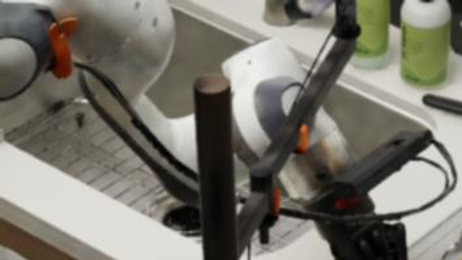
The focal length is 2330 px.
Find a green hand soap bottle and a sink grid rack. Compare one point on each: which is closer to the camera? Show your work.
Green hand soap bottle: pixel (426, 54), depth ≈ 313.9 cm
Sink grid rack: pixel (77, 116), depth ≈ 350.1 cm
Depths: 313.9 < 350.1
Answer: green hand soap bottle
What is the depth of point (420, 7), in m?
3.110
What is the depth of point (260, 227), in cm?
245.5
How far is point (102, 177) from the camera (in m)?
3.423
